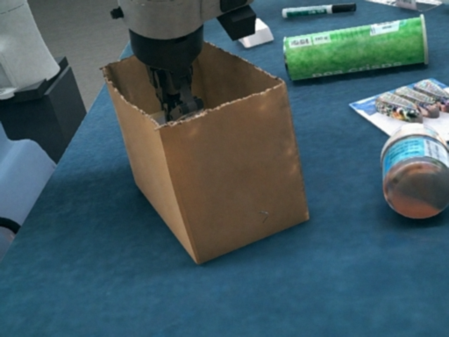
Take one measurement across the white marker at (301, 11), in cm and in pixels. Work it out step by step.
Real size ~ 9.7 cm
Endpoints: (282, 13), (331, 9)
Apparent size = sqrt((331 - 282)**2 + (13 - 9)**2) = 49 px
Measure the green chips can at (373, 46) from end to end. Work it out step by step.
Real size ~ 19.7 cm
Endpoints: (284, 59), (423, 39)
Apparent size = sqrt((423 - 284)**2 + (59 - 39)**2) = 140 px
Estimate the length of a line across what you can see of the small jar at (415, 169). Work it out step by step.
Real size ~ 8.0 cm
Endpoints: (415, 136), (415, 218)
Apparent size = 218 - 136 = 82 px
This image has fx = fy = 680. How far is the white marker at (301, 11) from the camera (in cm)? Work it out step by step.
Distance = focal length * real size / apparent size = 680 * 9.7 / 49 = 134.6 cm
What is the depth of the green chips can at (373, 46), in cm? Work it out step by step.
Distance = focal length * real size / apparent size = 680 * 19.7 / 140 = 95.7 cm
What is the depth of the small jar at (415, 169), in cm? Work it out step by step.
Distance = focal length * real size / apparent size = 680 * 8.0 / 82 = 66.3 cm
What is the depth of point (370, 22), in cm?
119.9
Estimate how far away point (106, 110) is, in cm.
110.7
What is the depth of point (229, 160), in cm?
63.9
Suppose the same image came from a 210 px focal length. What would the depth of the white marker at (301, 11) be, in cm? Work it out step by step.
Distance = focal length * real size / apparent size = 210 * 9.7 / 49 = 41.6 cm
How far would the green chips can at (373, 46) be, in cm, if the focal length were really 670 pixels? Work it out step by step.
Distance = focal length * real size / apparent size = 670 * 19.7 / 140 = 94.3 cm
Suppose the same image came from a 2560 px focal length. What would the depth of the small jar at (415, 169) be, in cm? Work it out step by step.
Distance = focal length * real size / apparent size = 2560 * 8.0 / 82 = 249.8 cm
